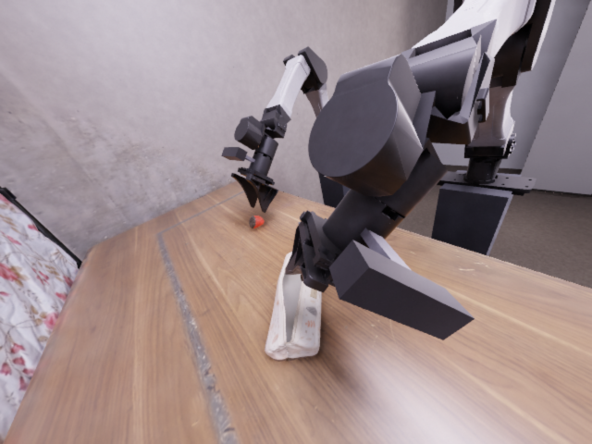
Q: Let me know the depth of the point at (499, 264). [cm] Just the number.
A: 32.3
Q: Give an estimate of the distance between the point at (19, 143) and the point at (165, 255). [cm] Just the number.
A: 63.7
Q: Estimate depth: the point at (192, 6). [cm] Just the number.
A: 79.8
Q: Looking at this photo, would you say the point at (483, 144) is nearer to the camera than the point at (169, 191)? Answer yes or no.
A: Yes
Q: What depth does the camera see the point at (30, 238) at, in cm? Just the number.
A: 59.4
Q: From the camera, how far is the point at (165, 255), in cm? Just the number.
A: 61.0
